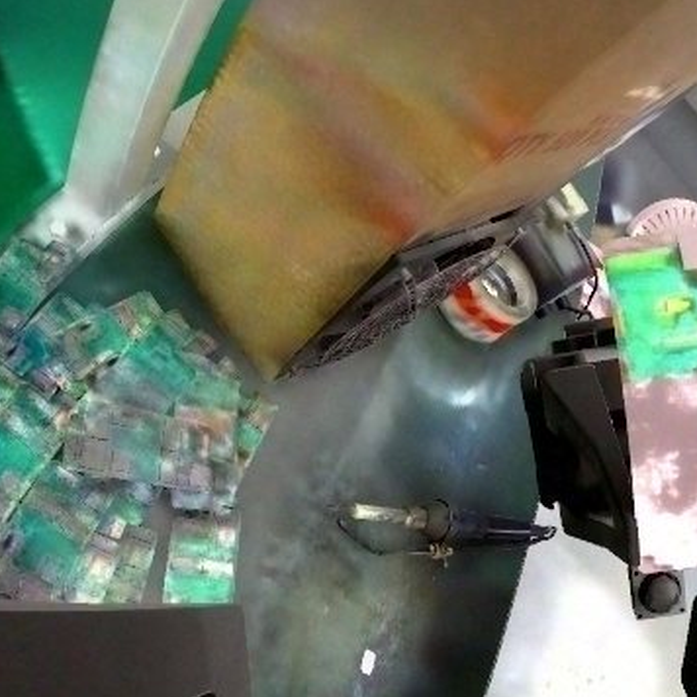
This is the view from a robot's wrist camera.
Q1. Does the camera see the soldering iron at [431, 523] at a greater distance than the piled circuit board at [42, 553]?
A1. Yes.

Q2. Measure the straight-line distance from the spot at [226, 547] to the soldering iron at [431, 523].
A2. 13.4 cm.

Q3. How far away from the viewer does the spot at [529, 466] sit?
A3. 47.0 cm.

Q4. I'd like to know which is nearer the camera: the spot at [627, 351] or the spot at [425, 232].
A4. The spot at [627, 351].

Q5. Is the spot at [28, 372] at a shallower depth than the spot at [292, 470]?
A5. Yes.

Q6. I want to know how far the spot at [226, 547] is from the camera.
A6. 31.2 cm.

